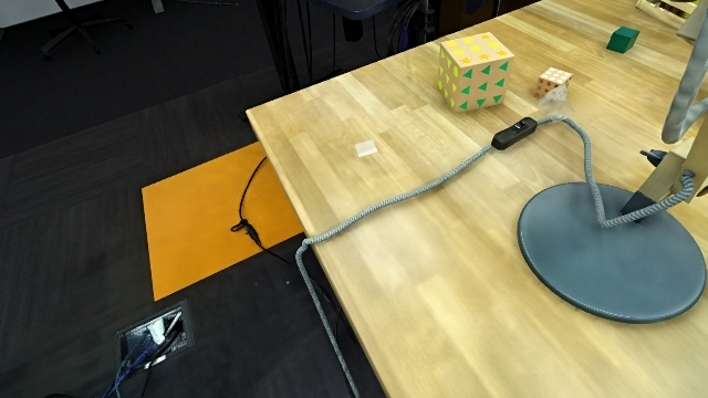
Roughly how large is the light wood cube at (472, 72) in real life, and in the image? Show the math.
Real size ≈ 9.9 cm
Opposite edges: (438, 80), (511, 64)
Size in the image = √((511 − 438)² + (80 − 64)²) = 75 px
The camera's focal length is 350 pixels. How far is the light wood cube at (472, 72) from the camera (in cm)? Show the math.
Distance = focal length × real size ÷ size in the image = 350 × 9.9 ÷ 75 = 46.2 cm
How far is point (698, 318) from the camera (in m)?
0.279
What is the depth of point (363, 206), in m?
0.392
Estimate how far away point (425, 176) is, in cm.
41.0
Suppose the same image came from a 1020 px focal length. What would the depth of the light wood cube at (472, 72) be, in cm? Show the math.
Distance = focal length × real size ÷ size in the image = 1020 × 9.9 ÷ 75 = 134.6 cm
